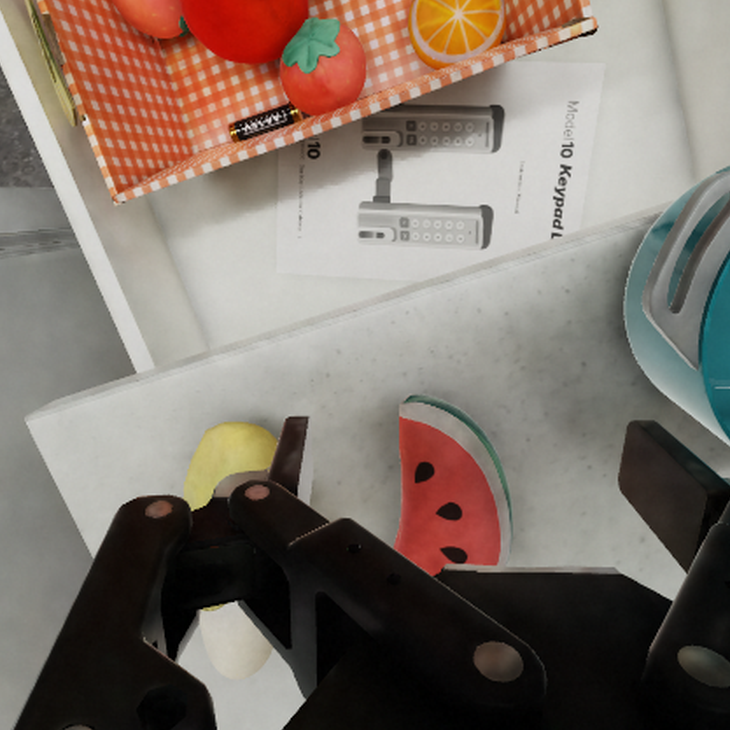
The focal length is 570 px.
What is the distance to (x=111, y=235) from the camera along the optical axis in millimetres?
346

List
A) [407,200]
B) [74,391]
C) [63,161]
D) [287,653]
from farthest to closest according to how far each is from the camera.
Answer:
[74,391]
[407,200]
[63,161]
[287,653]

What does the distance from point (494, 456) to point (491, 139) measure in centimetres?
24.4

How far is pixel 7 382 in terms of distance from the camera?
0.387m

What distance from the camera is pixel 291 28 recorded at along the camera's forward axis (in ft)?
1.091

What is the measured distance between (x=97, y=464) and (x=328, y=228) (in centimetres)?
22.4

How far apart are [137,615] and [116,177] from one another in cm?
29.6

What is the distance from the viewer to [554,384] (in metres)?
0.268

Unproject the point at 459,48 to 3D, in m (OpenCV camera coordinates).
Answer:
(0.055, -0.185, 0.333)

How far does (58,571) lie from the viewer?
0.381m

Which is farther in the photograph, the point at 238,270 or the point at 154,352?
the point at 238,270

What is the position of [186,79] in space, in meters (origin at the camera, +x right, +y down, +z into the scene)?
(-0.123, -0.196, 0.383)

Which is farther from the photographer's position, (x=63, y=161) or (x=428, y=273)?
(x=428, y=273)

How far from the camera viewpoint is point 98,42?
1.067ft

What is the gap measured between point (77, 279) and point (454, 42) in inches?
14.67

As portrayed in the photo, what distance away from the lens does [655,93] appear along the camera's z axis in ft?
1.236

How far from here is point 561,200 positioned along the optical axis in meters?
0.396
